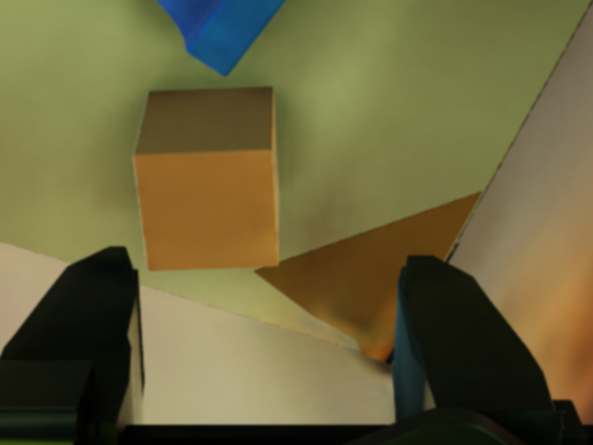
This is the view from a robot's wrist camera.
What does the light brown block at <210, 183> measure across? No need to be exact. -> That'd be about 0.03 m.
